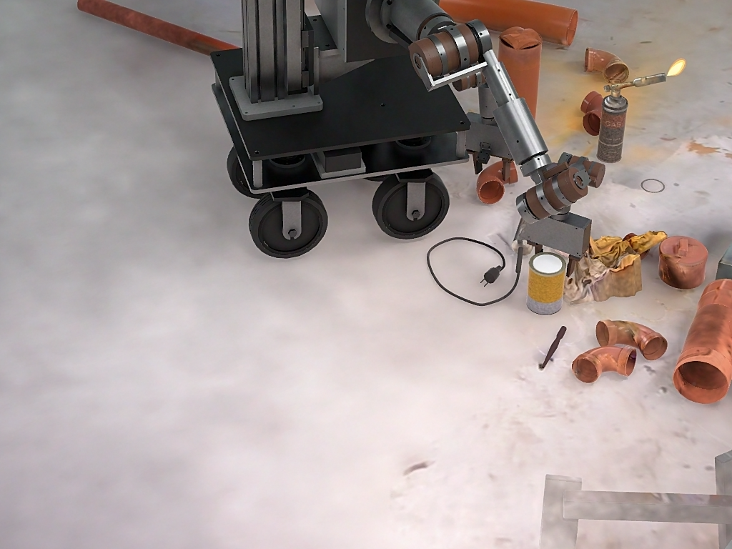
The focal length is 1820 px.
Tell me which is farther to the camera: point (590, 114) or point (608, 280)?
point (590, 114)

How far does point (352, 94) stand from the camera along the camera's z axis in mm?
4267

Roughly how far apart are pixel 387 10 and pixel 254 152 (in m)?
0.453

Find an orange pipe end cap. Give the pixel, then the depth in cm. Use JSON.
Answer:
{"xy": [683, 272], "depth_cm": 428.8}

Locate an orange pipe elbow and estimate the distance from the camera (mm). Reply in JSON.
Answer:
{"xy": [643, 336], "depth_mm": 4101}

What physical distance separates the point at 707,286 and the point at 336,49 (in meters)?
1.012

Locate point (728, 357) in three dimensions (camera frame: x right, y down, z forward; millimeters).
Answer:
(794, 181, 3973)

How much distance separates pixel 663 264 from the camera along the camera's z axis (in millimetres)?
4312

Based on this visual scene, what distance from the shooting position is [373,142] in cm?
412.2

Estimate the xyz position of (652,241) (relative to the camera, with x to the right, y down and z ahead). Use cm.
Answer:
(68.5, -8.0, 434.6)

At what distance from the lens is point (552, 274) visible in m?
4.160

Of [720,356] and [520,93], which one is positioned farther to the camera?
[520,93]

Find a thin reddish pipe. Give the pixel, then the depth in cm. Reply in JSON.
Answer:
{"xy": [151, 26], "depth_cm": 515.2}

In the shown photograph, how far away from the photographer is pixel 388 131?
4148mm

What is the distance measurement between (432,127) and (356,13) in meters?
0.331

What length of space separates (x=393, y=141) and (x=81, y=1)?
4.606 ft

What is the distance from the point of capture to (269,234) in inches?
170.01

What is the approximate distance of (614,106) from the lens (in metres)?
4.625

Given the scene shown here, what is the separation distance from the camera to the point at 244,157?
4.217m

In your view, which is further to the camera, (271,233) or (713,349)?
(271,233)

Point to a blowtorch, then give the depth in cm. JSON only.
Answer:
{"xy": [614, 101], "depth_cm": 462.8}
